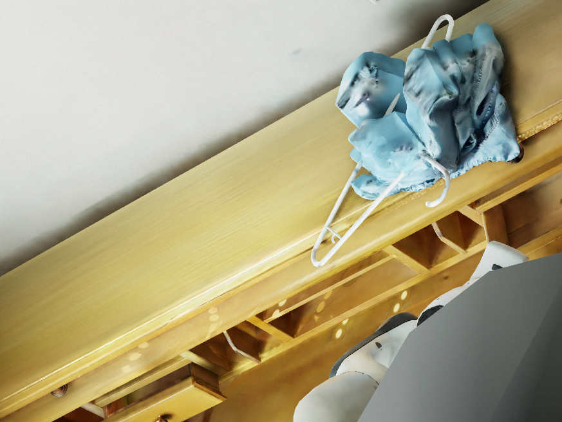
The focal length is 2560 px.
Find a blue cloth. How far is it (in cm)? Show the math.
Position in the image: (441, 129)
Edges: (353, 131), (501, 94)
Apparent size = sqrt((501 - 353)^2 + (131 - 94)^2) = 153 px
Physical size ≈ 23.6 cm
Distance from the camera = focal length * physical size / apparent size = 2560 * 23.6 / 153 = 394.9 cm
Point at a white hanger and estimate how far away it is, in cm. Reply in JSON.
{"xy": [334, 210], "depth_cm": 385.6}
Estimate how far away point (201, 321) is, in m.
4.025
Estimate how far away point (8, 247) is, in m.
4.269
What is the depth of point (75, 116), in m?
3.987
